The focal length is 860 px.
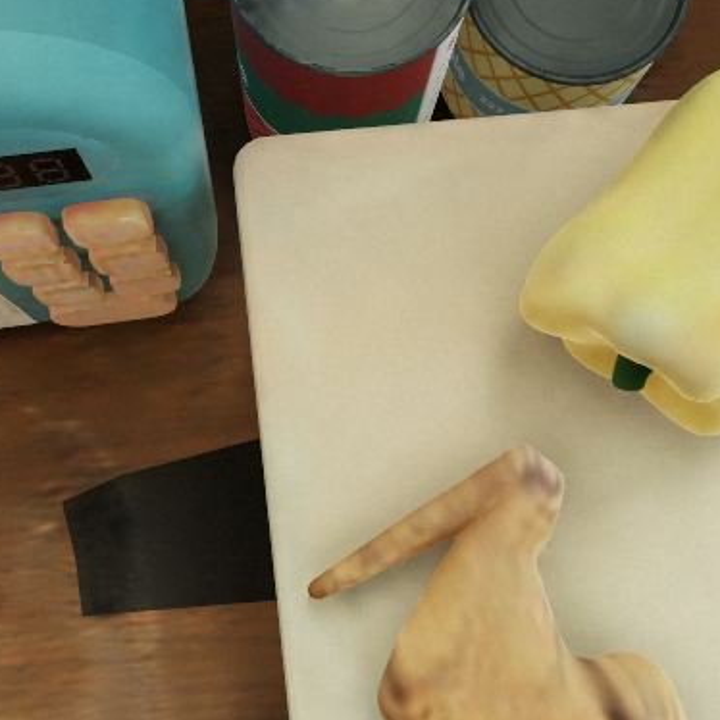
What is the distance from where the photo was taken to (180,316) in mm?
281

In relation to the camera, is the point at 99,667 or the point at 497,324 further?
the point at 99,667

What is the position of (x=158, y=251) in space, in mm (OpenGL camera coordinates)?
(-49, 26, -208)

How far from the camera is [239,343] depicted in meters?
0.281

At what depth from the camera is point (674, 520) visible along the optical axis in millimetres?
177

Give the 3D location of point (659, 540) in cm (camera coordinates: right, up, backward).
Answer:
(6.1, -3.7, -17.6)

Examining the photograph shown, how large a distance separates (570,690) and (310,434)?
6.9 cm

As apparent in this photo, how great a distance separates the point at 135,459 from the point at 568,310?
6.54 inches

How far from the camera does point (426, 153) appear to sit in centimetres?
18.8

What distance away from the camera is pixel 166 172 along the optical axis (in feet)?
0.572

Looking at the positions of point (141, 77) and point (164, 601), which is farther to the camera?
point (164, 601)

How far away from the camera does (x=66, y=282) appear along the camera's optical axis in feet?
0.716

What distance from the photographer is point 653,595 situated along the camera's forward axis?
174 mm

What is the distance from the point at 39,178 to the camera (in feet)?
0.536

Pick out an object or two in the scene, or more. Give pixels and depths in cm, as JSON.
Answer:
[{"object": "toy chicken wing", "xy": [568, 707], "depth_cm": 14.8}]

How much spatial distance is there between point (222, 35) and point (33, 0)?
16.5 cm

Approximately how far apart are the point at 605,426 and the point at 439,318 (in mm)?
41

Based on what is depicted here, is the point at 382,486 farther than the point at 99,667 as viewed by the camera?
No
